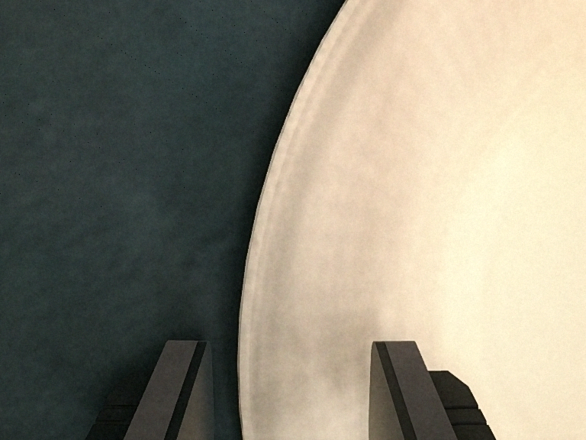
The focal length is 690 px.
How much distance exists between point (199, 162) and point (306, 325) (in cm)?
3.4

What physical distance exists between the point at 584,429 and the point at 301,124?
0.125 m

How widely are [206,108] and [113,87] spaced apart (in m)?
0.015

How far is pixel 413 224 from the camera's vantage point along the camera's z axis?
13.1 cm

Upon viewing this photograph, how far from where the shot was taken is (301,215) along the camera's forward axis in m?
0.112

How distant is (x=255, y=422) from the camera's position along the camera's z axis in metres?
0.118

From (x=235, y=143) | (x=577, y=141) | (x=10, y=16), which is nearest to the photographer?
(x=10, y=16)

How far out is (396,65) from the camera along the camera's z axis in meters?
0.115

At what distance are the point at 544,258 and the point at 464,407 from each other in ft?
0.227

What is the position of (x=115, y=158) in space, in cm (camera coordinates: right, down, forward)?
(-2.7, -0.9, 10.4)

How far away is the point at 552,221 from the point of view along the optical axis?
0.517 ft

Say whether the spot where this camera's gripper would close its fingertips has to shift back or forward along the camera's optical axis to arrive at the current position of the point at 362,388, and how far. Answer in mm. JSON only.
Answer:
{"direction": "forward", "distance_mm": 19}

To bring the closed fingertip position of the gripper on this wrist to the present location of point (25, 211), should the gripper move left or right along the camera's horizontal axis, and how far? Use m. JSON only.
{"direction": "left", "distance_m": 0.038}

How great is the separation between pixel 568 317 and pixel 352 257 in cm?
7.5

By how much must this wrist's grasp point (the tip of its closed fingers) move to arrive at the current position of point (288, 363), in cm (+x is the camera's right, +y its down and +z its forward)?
(-0.1, -0.6, 0.7)

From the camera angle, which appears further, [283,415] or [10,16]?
[283,415]

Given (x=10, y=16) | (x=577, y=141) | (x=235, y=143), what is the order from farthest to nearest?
(x=577, y=141) > (x=235, y=143) > (x=10, y=16)

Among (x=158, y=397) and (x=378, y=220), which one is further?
(x=378, y=220)

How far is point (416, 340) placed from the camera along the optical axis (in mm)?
142

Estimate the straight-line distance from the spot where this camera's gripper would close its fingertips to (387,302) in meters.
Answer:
0.031

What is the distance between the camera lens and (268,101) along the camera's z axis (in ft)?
0.380

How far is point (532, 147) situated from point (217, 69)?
76 mm

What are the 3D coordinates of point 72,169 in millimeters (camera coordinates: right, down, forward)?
(-32, -7, 101)

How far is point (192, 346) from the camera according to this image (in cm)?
11.0

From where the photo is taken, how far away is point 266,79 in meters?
0.115

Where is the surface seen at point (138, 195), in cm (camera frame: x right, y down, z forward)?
(-2.4, -0.4, 10.7)

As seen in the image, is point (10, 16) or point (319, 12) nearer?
point (10, 16)
